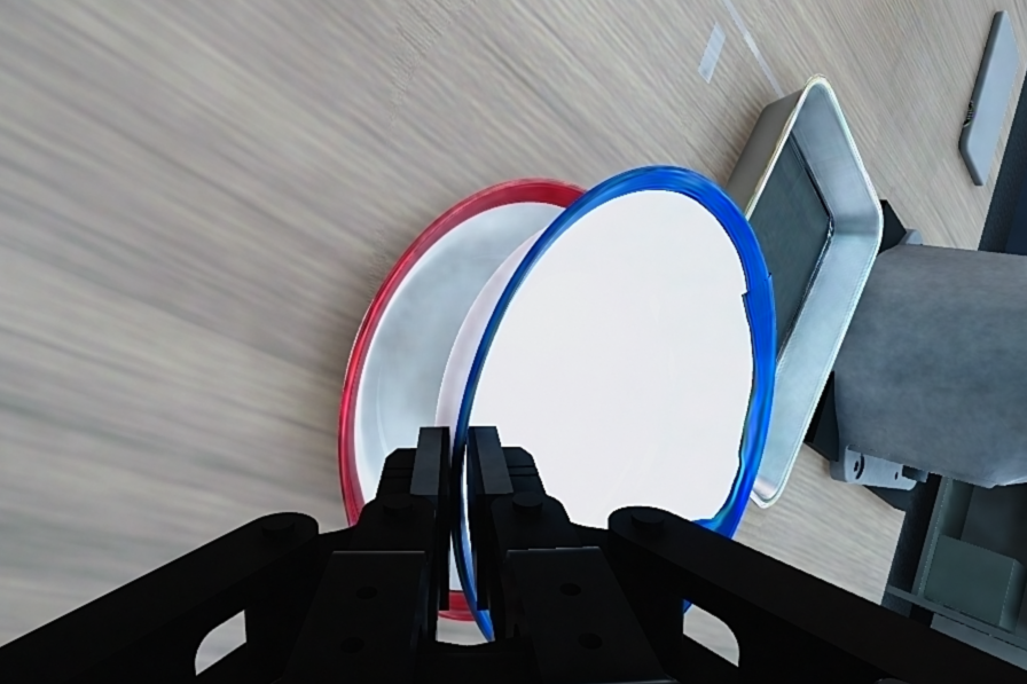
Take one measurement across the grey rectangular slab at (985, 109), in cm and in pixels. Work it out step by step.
Actual size ≈ 13.5 cm
Edges: (969, 172), (1009, 24)
Apparent size = √((1009 − 969)² + (172 − 24)²) = 153 px
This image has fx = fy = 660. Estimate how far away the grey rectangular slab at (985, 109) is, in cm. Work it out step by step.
Distance = focal length × actual size ÷ apparent size = 660 × 13.5 ÷ 153 = 58.2 cm
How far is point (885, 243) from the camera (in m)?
0.447
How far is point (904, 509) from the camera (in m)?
0.528
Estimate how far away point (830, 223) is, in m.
0.405
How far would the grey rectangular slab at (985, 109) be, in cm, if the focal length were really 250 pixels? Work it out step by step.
Distance = focal length × actual size ÷ apparent size = 250 × 13.5 ÷ 153 = 22.1 cm
